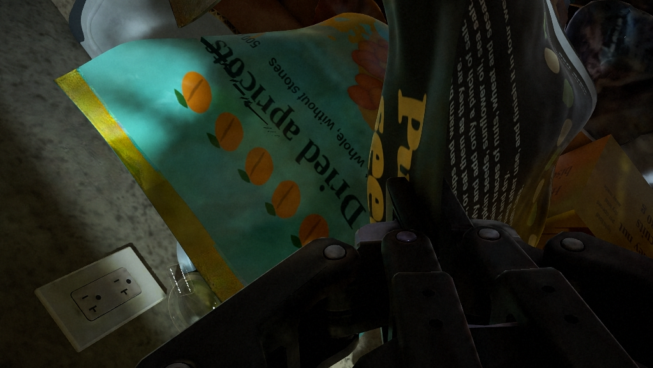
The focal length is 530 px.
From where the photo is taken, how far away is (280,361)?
11.0 centimetres

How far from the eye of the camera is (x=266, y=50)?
0.37m

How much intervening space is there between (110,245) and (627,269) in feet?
1.80

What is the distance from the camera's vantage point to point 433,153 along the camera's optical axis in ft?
0.46

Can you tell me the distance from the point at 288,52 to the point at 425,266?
284 millimetres

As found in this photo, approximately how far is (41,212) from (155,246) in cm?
12.5

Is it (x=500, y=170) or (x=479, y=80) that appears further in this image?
(x=500, y=170)

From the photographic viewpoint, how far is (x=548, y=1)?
0.31 metres

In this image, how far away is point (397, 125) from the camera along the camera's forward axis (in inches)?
6.88

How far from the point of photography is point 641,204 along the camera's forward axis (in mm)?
403

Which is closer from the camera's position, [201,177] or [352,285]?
[352,285]

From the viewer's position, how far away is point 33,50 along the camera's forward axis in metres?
0.66

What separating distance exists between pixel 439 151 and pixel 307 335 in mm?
56

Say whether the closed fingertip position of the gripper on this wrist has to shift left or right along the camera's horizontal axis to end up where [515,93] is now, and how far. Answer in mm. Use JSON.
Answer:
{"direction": "right", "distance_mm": 52}

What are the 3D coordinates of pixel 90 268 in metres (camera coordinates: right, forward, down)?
(-0.235, 0.527, 0.084)

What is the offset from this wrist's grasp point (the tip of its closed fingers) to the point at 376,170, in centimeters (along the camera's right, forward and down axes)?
(-1.0, 2.3, -1.2)

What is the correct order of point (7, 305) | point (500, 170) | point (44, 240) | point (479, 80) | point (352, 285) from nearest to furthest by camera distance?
1. point (352, 285)
2. point (479, 80)
3. point (500, 170)
4. point (7, 305)
5. point (44, 240)

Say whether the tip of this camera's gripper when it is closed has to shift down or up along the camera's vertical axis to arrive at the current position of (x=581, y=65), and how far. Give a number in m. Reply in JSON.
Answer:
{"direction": "up", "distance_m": 0.077}

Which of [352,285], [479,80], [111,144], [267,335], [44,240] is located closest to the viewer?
[267,335]

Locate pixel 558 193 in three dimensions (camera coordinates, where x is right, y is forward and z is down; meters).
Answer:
(0.167, 0.381, 0.007)

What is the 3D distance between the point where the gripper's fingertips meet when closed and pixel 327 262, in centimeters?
6.3

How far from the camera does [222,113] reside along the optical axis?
0.35 meters

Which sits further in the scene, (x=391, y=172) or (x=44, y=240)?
(x=44, y=240)

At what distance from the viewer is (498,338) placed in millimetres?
99

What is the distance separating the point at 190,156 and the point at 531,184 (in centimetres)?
20.7

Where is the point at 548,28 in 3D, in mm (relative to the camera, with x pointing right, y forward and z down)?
(125, 298, -88)

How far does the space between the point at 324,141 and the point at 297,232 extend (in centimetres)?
6.7
